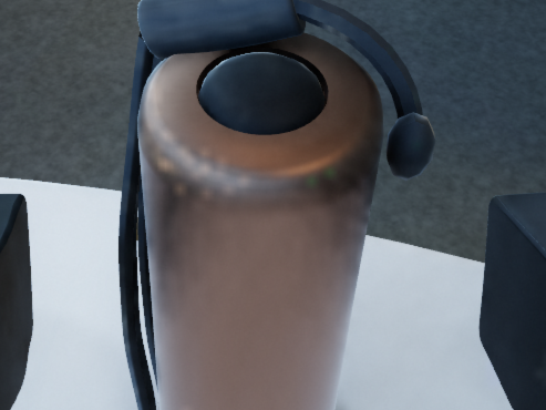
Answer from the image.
Estimate the distance that separates the spot at (7,74) and the flashlight located at (227,110). Answer in millimeters. 1303 millimeters
What's nearer the camera in this picture, the flashlight located at (227,110) or the spot at (19,263)? the flashlight located at (227,110)
Looking at this photo, what's the depth of the spot at (52,360) in millimeters? 177 millimeters
Find the depth of the spot at (215,341). Answer in millimeters. 105 millimeters
The spot at (7,74) — depth in millimeters? 1326 millimeters
I'd like the distance from the camera to the spot at (402,113). Answer in millimeters. 99 millimeters
How much distance separates the camera from the spot at (341,380) in millimeters? 178 millimeters
